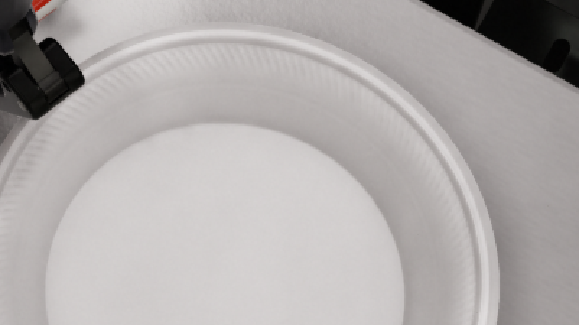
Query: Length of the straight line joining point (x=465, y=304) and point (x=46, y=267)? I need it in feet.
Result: They're about 0.6 feet apart.
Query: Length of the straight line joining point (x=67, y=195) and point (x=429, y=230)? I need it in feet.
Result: They're about 0.5 feet apart.
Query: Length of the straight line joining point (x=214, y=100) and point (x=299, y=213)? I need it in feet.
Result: They're about 0.2 feet apart.
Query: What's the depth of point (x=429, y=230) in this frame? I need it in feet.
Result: Somewhere near 4.7 feet.
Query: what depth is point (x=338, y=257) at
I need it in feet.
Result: 4.7 feet, roughly.
